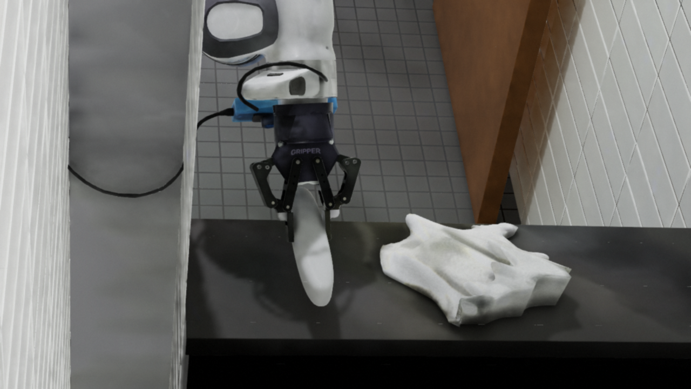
Measured in 3D, the distance from the white cloth @ (428, 249) to the door @ (496, 118) is 1.27 metres.
The 3D distance between point (19, 12) and the elongated white bar @ (306, 213) comes to 1.03 metres.
In camera coordinates, the door @ (496, 118) has a depth of 3.28 metres.
Between the white cloth @ (428, 249) and point (19, 12), the one that comes first in depth is point (19, 12).
The distance between the lens and the elongated white bar @ (306, 213) is 2.02 metres.
